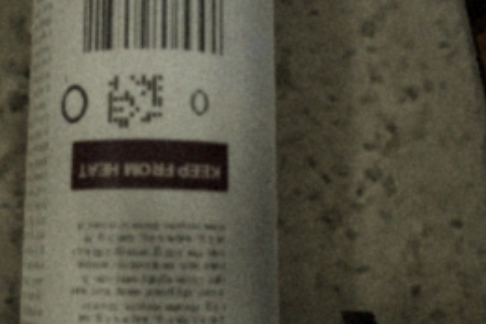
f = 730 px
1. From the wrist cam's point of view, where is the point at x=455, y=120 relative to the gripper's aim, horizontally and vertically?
Right: 78 mm, then up: 32 mm
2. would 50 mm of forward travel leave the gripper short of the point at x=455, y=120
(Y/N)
N
